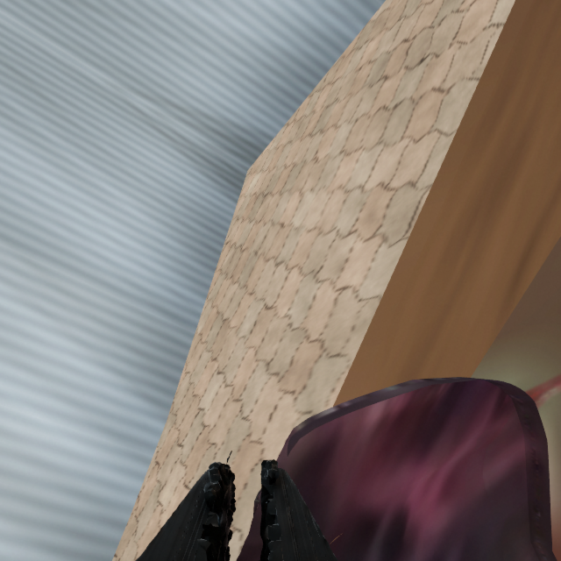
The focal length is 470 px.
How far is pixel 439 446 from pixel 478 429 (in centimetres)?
1.6

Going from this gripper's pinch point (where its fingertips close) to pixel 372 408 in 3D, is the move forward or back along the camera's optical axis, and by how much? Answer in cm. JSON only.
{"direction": "forward", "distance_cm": 2.4}

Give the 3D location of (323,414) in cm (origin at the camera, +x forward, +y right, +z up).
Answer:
(10.3, 0.9, -3.0)

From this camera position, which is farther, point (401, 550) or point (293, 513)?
point (401, 550)

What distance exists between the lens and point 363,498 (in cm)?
13.6

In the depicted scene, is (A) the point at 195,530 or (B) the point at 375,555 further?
(B) the point at 375,555

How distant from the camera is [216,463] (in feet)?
0.261

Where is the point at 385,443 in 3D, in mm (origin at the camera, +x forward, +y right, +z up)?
(130, 29, -45)

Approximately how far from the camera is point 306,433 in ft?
0.318

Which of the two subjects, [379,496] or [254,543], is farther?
[379,496]

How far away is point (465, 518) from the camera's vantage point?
0.156 m

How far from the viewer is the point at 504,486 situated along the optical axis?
0.154 m

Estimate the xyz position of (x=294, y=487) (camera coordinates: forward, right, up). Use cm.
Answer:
(7.9, 0.2, -3.5)

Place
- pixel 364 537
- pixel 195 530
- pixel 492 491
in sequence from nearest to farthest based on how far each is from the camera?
pixel 195 530 → pixel 364 537 → pixel 492 491

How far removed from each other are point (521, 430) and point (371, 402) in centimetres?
7.2

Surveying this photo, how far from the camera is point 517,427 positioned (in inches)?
5.80

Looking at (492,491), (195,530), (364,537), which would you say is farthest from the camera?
(492,491)

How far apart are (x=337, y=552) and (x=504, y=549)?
0.230ft

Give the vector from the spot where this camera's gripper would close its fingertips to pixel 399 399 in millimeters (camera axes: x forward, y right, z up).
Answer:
(29, 38, 11)

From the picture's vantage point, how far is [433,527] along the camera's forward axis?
154 mm

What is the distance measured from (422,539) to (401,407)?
6.0 centimetres

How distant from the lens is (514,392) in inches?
5.50

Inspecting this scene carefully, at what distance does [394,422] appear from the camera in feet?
0.415

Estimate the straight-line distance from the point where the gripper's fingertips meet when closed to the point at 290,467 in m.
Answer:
0.010

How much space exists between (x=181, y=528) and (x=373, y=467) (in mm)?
82
